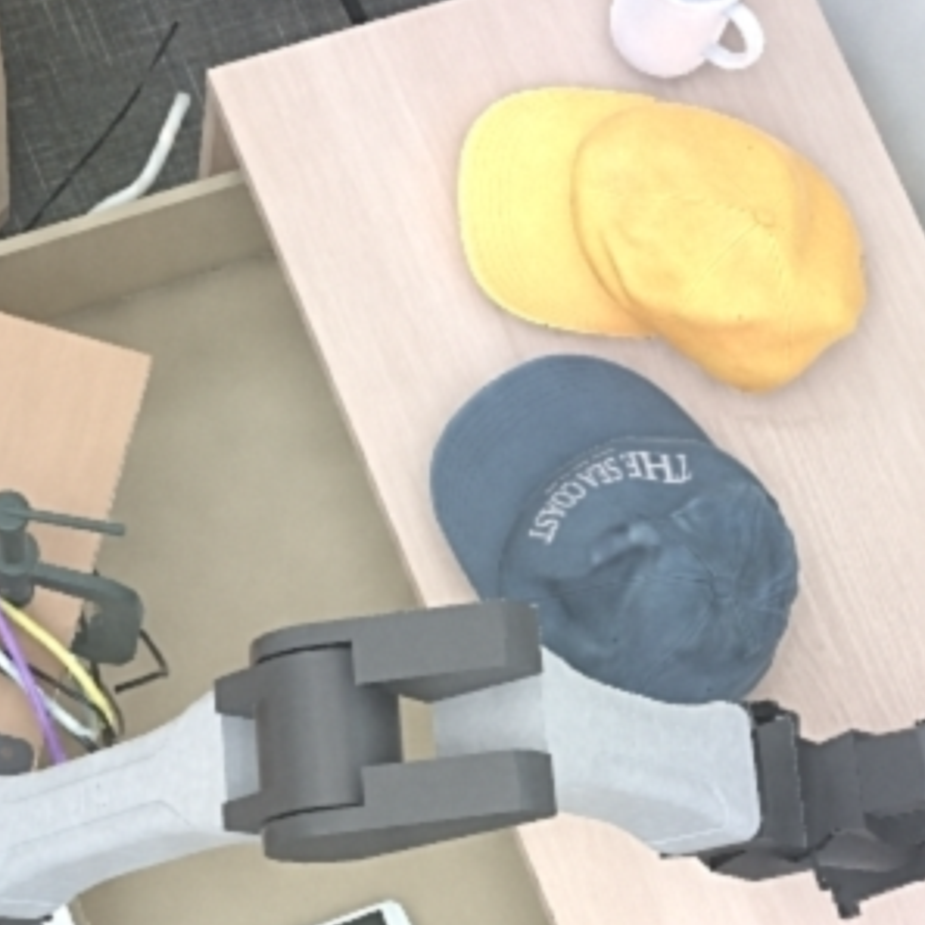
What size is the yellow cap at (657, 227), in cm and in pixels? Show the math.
Actual size ~ 26.5 cm
Edge pixels: (461, 162), (865, 297)
Size in pixels = sqrt((865 - 461)**2 + (297 - 162)**2) = 426 px
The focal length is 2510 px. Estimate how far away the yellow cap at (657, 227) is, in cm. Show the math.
Depth = focal length * actual size / size in pixels = 2510 * 26.5 / 426 = 156.1 cm
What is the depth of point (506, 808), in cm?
100.5
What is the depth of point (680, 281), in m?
1.512
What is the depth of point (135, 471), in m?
1.695
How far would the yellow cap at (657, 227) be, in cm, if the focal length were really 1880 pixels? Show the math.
Depth = focal length * actual size / size in pixels = 1880 * 26.5 / 426 = 116.9 cm
